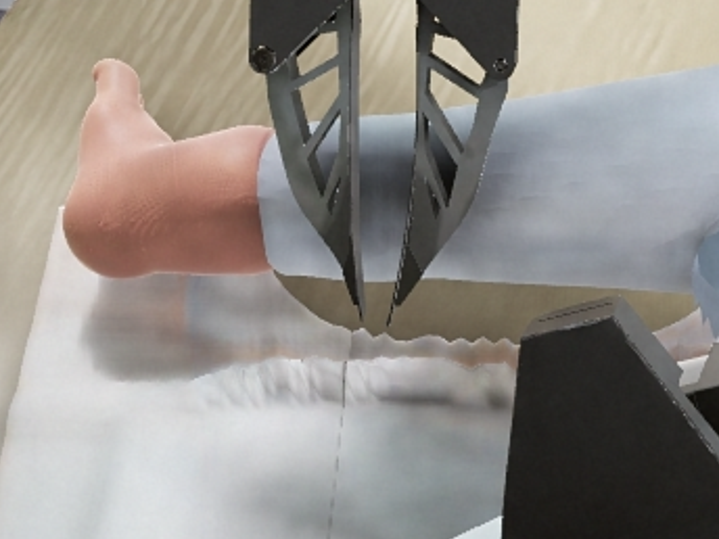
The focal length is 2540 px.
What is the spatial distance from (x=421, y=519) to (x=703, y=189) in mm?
114

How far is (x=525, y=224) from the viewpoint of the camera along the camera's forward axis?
636 mm

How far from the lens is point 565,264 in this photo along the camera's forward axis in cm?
64.0

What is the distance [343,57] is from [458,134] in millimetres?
45

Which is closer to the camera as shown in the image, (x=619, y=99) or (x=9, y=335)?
(x=619, y=99)

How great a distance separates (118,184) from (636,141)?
149 millimetres

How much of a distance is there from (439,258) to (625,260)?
0.053m

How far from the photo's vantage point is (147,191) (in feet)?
2.240

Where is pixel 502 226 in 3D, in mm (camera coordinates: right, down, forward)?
(36, -11, 640)

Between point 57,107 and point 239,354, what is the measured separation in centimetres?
13.2

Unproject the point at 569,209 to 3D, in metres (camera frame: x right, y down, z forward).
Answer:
(0.052, -0.015, 0.629)

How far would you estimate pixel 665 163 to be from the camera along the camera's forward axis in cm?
61.6

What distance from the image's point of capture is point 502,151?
639 millimetres

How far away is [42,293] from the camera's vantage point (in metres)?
0.722

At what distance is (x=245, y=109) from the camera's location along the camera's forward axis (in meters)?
0.785

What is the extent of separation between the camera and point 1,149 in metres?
0.776

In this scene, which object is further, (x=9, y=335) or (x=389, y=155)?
(x=9, y=335)

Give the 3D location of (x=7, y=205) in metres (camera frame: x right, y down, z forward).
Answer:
(-0.105, -0.019, 0.758)

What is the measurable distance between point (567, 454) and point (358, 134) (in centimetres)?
25.2

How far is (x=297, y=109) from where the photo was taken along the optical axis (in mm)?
630
